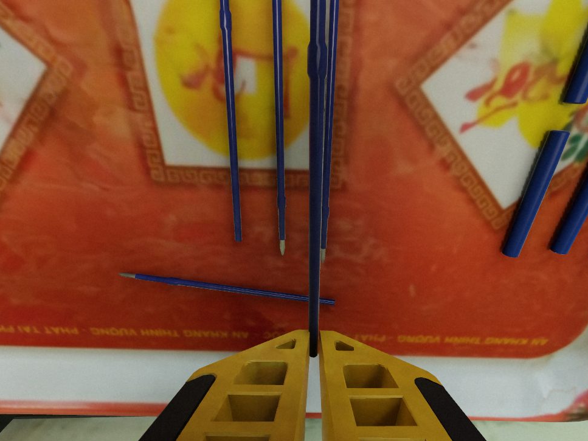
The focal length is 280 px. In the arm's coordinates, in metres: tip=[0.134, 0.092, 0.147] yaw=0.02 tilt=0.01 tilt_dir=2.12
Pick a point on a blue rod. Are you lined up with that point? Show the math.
Blue rod: at (584, 196)
Spot straight below the gripper: (314, 261)
Gap right in the picture ≈ 0.113 m
Gap up in the picture ≈ 0.038 m
Picture right, in the arm's axes = (cos(yaw), sin(yaw)) = (cos(0.02), sin(0.02)) = (1.000, 0.020)
Picture up, in the arm's axes = (-sin(yaw), cos(yaw)) = (-0.020, 1.000)
Move = gap right × picture right + gap up × picture up = 0.113 × (1.000, 0.020) + 0.038 × (-0.020, 1.000) = (0.112, 0.040) m
New position = tip + move = (0.134, 0.092) + (0.112, 0.040) = (0.246, 0.132) m
Length of the move = √(0.112² + 0.040²) = 0.119 m
Lined up (within 0.02 m)? 0.119 ≥ 0.02, so no
